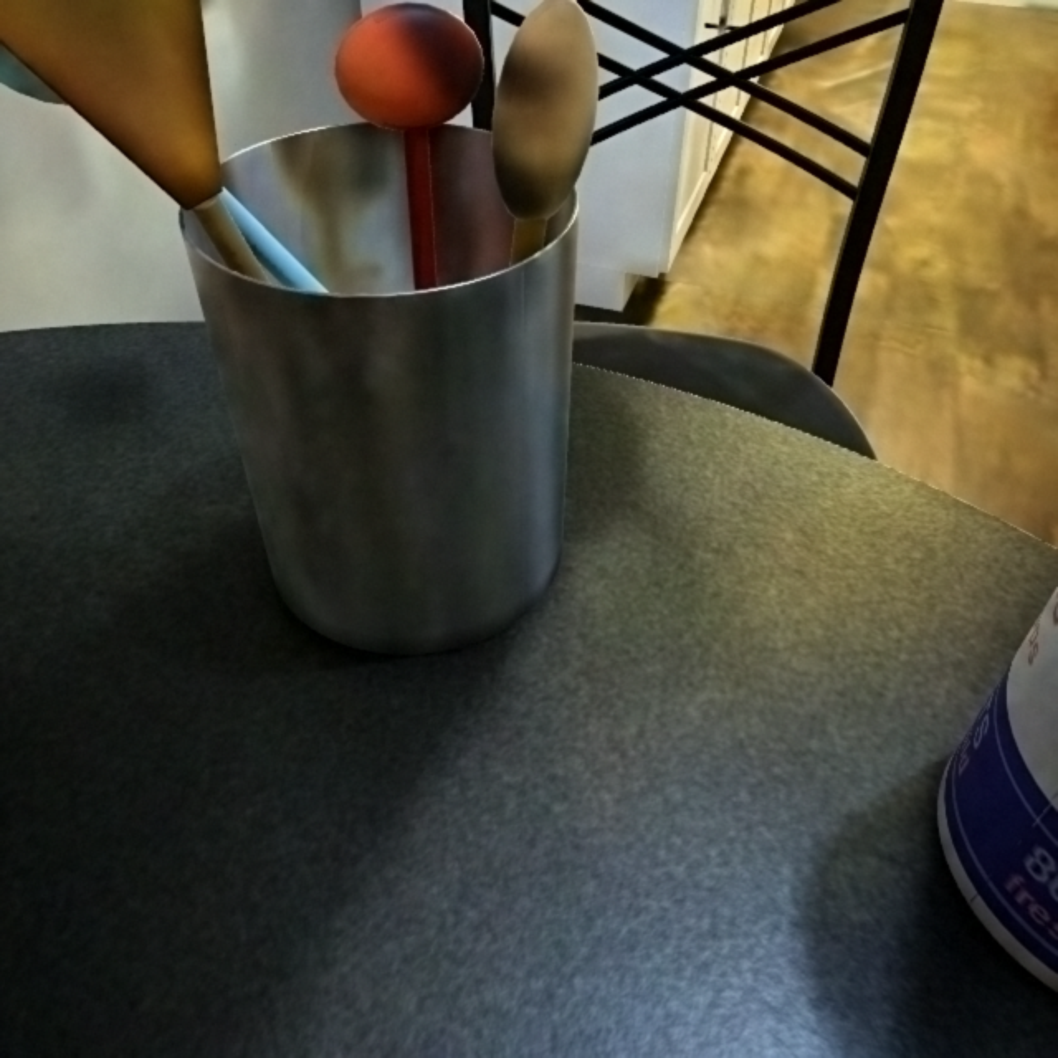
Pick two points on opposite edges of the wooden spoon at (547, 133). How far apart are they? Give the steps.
Physical size ≈ 2.6 cm
Edges: (492, 126), (591, 139)
Apparent size = √((591 - 492)² + (139 - 126)²) = 100 px
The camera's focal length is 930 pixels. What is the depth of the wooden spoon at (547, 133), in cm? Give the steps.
Distance from the camera = focal length × physical size / apparent size = 930 × 2.6 / 100 = 24.2 cm
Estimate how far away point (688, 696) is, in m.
0.341
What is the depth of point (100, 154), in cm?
122.3
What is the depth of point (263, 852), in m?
0.296
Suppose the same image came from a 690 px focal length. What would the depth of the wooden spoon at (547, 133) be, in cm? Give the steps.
Distance from the camera = focal length × physical size / apparent size = 690 × 2.6 / 100 = 17.9 cm
